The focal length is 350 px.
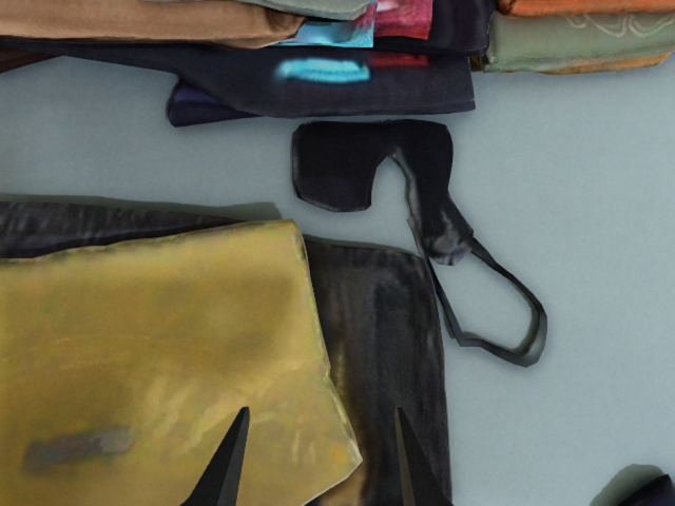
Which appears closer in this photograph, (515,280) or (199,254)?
(199,254)

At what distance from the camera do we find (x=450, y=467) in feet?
0.638

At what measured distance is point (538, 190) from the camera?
0.762ft

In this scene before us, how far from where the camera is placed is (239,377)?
175mm

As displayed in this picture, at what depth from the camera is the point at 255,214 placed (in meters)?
0.222

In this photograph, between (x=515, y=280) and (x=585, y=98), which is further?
(x=585, y=98)

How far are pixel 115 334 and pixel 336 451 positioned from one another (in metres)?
0.123

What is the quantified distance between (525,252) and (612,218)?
6.4cm

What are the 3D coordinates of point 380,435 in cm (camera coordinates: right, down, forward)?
(2.3, 9.6, 18.7)

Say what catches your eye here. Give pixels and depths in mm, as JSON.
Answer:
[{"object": "black bra", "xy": [349, 166], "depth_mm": 226}, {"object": "navy folded garment", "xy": [197, 102], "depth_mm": 223}]

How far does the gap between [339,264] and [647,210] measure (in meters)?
0.206

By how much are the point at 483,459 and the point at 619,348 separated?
0.106 m

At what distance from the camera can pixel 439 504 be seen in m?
0.082

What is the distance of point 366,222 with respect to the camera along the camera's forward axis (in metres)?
0.224

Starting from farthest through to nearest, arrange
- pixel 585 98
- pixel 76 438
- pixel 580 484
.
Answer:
pixel 585 98 → pixel 580 484 → pixel 76 438

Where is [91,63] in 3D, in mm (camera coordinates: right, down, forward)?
(-167, -128, 241)

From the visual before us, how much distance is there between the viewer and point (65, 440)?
0.166m

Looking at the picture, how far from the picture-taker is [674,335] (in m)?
0.215
